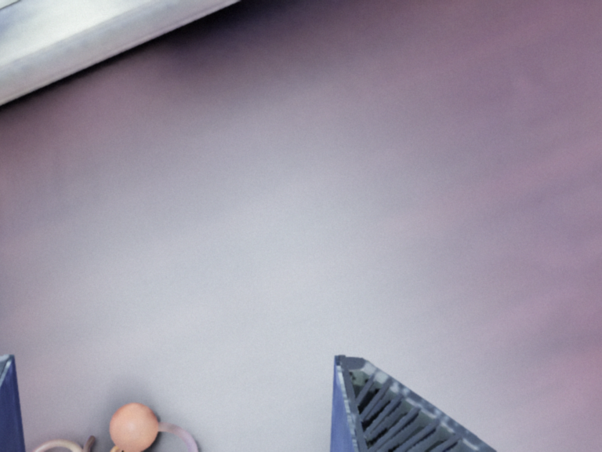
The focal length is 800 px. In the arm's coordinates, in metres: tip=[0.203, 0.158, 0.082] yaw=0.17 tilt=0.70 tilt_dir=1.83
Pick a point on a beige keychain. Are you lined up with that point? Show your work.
Beige keychain: pixel (138, 435)
Going straight down, the gripper lands at: (233, 416)
Offset right in the image ≈ -0.028 m
Offset up in the image ≈ -0.006 m
Image right, in the arm's axes = (cos(yaw), sin(yaw)) = (cos(0.17), sin(0.17)) = (0.986, 0.169)
Image up, in the arm's axes = (-sin(yaw), cos(yaw)) = (-0.169, 0.986)
Move = offset right · image right + offset up · image up = -0.028 · (0.986, 0.169) + (-0.006) · (-0.169, 0.986) = (-0.027, -0.011) m
Goal = tip + move = (0.203, 0.158) + (-0.027, -0.011) = (0.176, 0.147) m
Length of the move = √((-0.027)² + (-0.011)²) = 0.029 m
Lined up (within 0.02 m)? 0.029 ≥ 0.02, so no
